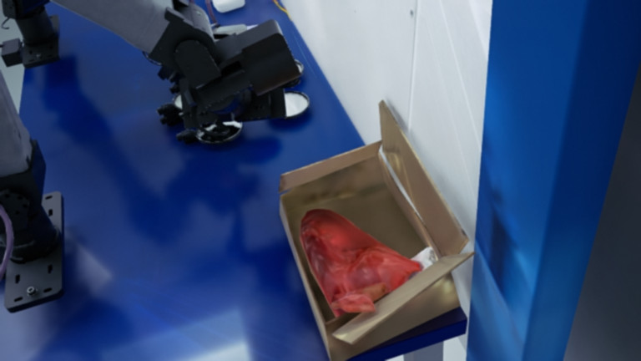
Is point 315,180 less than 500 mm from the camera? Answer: no
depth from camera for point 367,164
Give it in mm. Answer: 879 mm
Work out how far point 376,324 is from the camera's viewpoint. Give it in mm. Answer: 584 mm
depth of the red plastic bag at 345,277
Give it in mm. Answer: 717 mm
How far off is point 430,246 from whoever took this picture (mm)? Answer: 770 mm
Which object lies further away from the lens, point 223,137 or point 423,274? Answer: point 223,137
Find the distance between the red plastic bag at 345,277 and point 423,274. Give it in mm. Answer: 97 mm
